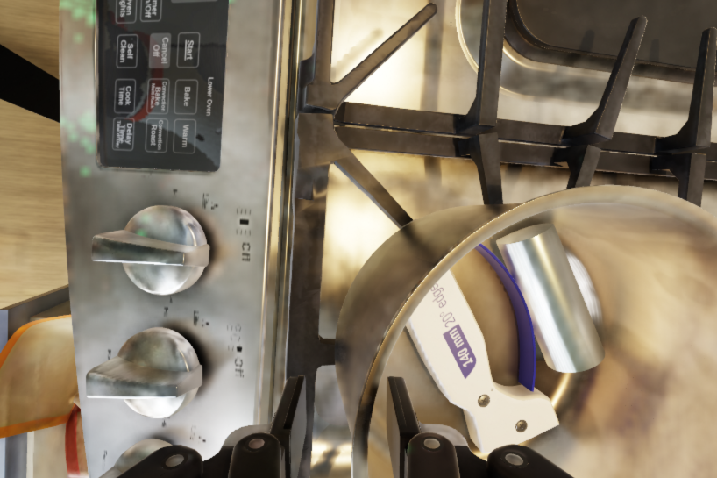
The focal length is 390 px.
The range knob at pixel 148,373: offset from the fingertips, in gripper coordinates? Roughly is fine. 11 cm left; 2 cm down; 7 cm forward.
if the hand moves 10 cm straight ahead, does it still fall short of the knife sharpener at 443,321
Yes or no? No.
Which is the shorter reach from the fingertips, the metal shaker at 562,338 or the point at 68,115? The metal shaker.
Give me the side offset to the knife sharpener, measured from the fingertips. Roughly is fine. 5 cm right.
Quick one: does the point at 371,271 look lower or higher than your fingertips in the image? Higher.
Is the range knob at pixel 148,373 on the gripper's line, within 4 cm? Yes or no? No.
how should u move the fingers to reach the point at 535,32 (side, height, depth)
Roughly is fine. 13 cm right; 19 cm up; 15 cm forward.
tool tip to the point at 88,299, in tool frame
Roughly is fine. 16 cm left; 1 cm up; 10 cm forward.
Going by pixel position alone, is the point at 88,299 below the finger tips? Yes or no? No.
